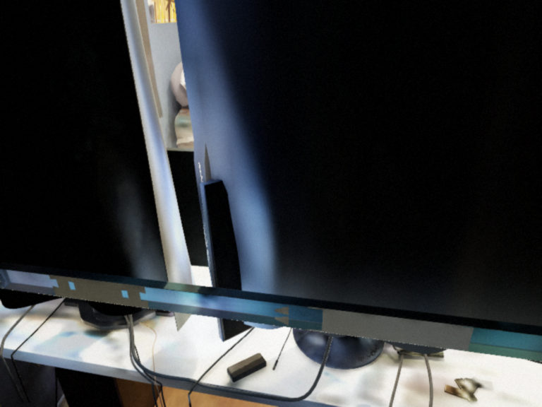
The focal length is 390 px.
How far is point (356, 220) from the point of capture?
62.2cm

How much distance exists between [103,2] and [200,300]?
0.517 meters

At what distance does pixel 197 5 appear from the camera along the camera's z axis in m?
0.532

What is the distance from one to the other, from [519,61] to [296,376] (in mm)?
674

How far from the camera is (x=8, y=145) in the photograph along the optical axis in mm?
735

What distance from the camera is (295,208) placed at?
0.643 metres

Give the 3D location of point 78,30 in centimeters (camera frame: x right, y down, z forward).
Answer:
(-30.5, -27.4, 62.5)

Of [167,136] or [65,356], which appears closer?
[65,356]

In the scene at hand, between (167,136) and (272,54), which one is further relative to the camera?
(167,136)

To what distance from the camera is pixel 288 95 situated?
559mm

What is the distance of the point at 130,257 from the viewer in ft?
2.527

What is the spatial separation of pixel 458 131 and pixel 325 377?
554 mm

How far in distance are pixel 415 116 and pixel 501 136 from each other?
0.117 m

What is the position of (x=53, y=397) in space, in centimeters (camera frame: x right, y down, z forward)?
(-82.9, 74.0, 150.7)

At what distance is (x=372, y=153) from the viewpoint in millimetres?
579

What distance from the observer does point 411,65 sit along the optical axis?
511 millimetres

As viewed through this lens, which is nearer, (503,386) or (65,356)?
(503,386)
